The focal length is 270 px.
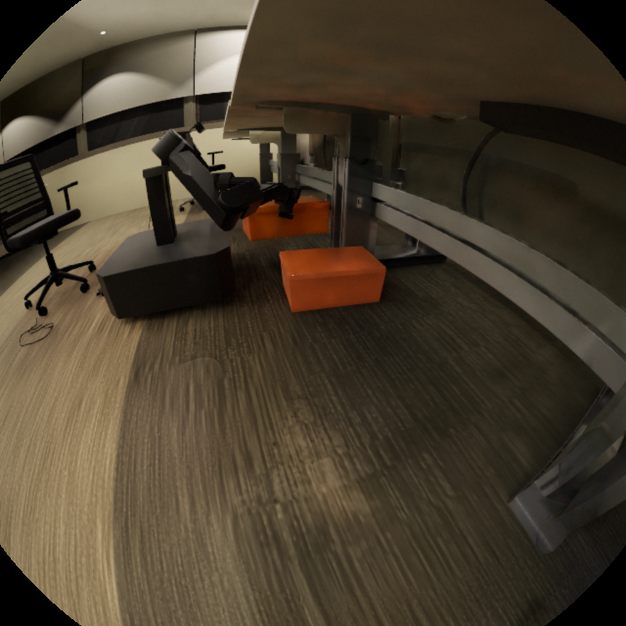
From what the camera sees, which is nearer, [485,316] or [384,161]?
[485,316]

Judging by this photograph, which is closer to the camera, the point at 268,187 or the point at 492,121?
the point at 492,121

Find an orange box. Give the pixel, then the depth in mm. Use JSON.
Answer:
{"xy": [351, 290], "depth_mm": 1094}

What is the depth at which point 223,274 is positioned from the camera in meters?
1.032

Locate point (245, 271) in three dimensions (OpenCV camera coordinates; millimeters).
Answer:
(-366, -224, 1404)

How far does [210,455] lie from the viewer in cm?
57.3

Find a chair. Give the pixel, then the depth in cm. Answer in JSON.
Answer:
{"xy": [27, 211], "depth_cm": 97.1}

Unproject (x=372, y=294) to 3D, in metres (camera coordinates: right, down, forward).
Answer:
(0.255, -0.078, 1.137)

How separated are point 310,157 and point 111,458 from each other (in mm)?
2742

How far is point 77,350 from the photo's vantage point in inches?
32.77

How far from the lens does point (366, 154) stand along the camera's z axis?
1064 millimetres

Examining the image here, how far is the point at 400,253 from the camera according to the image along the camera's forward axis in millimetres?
1499

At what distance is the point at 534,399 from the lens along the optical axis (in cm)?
67.7

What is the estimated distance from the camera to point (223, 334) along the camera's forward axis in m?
0.969

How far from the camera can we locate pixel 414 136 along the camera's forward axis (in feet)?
3.411

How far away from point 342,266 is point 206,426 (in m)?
0.767

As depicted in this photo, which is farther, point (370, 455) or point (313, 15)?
point (370, 455)

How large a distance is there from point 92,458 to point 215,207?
32.85 inches

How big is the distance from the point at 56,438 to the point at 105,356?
0.395 meters
